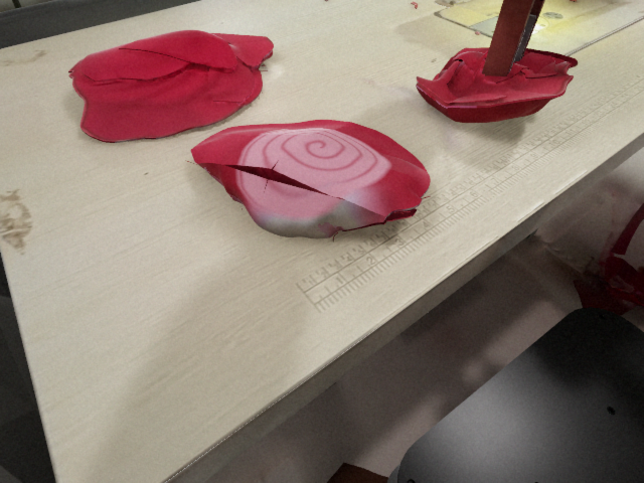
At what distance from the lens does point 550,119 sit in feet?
1.139

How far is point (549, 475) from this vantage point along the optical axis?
56.5 centimetres

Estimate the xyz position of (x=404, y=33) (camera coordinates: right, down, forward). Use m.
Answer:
(0.100, -0.254, 0.470)

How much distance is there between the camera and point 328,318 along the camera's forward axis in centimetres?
22.0

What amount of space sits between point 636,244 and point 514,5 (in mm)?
1332

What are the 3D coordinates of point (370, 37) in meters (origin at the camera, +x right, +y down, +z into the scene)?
(0.059, -0.245, 0.464)

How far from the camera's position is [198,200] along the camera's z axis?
28.4 centimetres

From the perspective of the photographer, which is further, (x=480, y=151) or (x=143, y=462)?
(x=480, y=151)

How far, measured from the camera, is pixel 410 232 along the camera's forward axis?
0.261m

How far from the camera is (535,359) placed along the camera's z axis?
26.73 inches

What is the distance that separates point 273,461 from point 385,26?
0.869 metres

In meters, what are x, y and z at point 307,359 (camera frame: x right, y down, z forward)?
(-0.008, 0.063, 0.204)

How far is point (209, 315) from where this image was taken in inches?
8.74

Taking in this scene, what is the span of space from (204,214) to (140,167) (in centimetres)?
8.2

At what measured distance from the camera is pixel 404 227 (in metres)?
0.264

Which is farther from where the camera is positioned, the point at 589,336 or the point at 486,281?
the point at 486,281

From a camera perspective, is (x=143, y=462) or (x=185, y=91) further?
(x=185, y=91)

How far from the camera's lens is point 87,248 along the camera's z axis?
0.839 feet

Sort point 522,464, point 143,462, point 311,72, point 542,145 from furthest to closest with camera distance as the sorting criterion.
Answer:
point 522,464 → point 311,72 → point 542,145 → point 143,462

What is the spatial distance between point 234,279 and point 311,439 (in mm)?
780

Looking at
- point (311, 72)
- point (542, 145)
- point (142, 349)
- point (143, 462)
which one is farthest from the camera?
point (311, 72)

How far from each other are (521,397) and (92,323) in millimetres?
657

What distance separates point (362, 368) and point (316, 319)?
83.1cm
